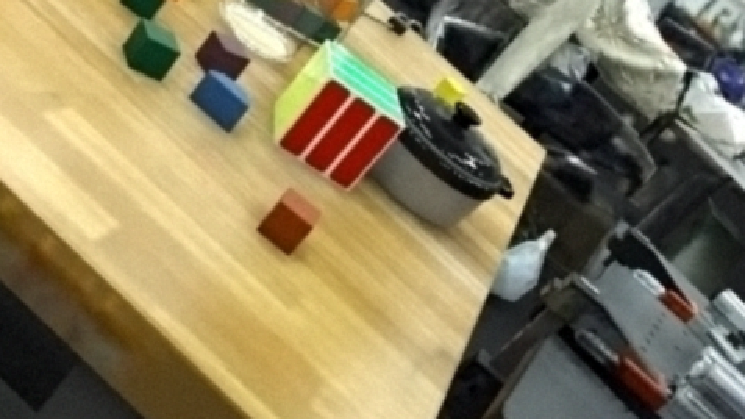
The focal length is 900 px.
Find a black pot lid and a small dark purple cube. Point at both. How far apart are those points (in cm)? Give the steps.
Black pot lid: pixel (445, 136), depth ≈ 70.5 cm
Small dark purple cube: pixel (228, 50), depth ≈ 65.3 cm
Difference in the image plane ≈ 17.4 cm
Depth difference = 70.5 - 65.3 = 5.2 cm
Straight-line distance = √(difference in the image plane² + depth difference²) = √(17.4² + 5.2²) = 18.2 cm
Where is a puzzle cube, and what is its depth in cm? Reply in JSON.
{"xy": [330, 89], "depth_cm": 62.9}
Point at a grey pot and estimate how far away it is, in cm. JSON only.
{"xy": [409, 175], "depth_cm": 70.9}
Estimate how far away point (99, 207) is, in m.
0.45
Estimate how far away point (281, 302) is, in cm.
50.0
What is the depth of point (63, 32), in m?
0.56
